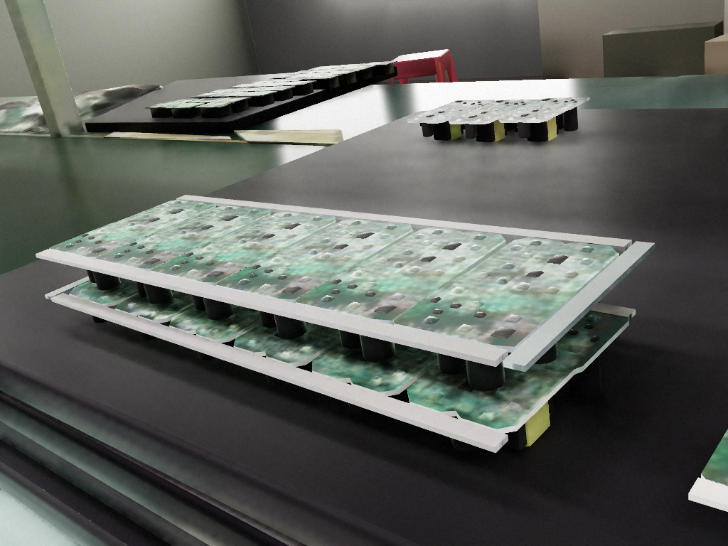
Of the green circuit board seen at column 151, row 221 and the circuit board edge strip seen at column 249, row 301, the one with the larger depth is the green circuit board.
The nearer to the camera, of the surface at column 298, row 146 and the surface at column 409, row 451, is the surface at column 409, row 451.
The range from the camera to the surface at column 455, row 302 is 0.168 meters.
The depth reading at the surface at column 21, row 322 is 0.289 meters.
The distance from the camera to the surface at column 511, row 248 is 0.192 meters.
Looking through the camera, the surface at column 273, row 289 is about 0.193 meters away.
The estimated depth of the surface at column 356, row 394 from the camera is 0.171 meters.
